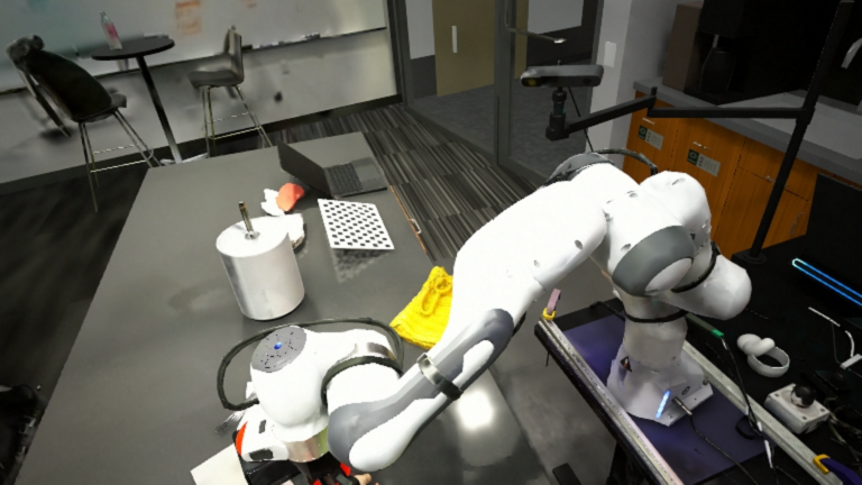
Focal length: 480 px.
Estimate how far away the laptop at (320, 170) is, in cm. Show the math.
Real size ~ 38.9 cm
Opposite edges: (279, 163), (384, 183)
Apparent size = sqrt((384 - 279)**2 + (183 - 163)**2) = 107 px
Distance from the camera = focal length * real size / apparent size = 480 * 38.9 / 107 = 174.5 cm
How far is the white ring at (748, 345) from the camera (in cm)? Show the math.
Real size ~ 7.5 cm
Opposite edges: (750, 366), (774, 343)
Apparent size = sqrt((774 - 750)**2 + (366 - 343)**2) = 33 px
Distance from the camera = focal length * real size / apparent size = 480 * 7.5 / 33 = 109.1 cm
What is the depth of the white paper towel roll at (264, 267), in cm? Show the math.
Real size ~ 16.3 cm
Opposite edges: (229, 278), (295, 259)
Apparent size = sqrt((295 - 229)**2 + (278 - 259)**2) = 69 px
Distance from the camera = focal length * real size / apparent size = 480 * 16.3 / 69 = 113.4 cm
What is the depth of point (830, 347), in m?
1.171
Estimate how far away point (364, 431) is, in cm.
51.9
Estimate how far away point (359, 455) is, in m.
0.523
